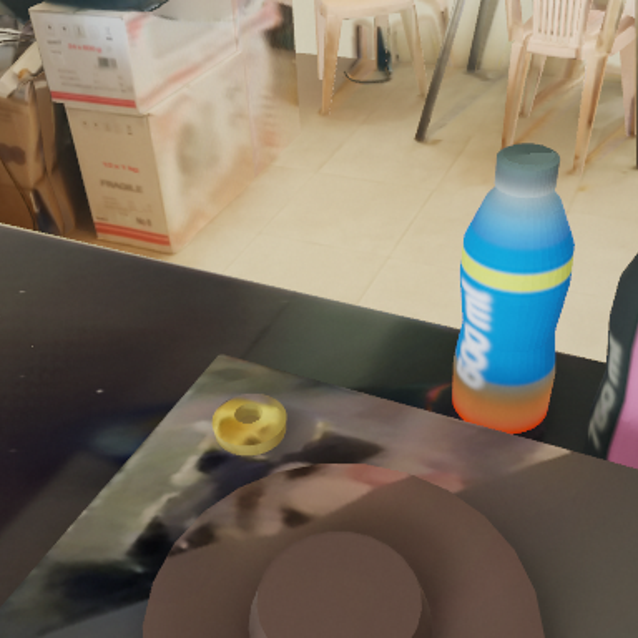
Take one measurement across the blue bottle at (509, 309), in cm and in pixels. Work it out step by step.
True size ≈ 5.9 cm
Endpoints: (462, 304), (559, 315)
Size in the image = √((559 − 462)² + (315 − 304)²) = 98 px
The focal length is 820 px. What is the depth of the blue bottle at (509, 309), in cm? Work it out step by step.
Distance from the camera = focal length × true size ÷ size in the image = 820 × 5.9 ÷ 98 = 49.4 cm
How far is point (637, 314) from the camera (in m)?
0.431
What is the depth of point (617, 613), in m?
0.354
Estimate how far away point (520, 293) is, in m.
0.477
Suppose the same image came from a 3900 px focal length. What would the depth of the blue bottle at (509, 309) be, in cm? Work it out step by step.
Distance from the camera = focal length × true size ÷ size in the image = 3900 × 5.9 ÷ 98 = 234.8 cm
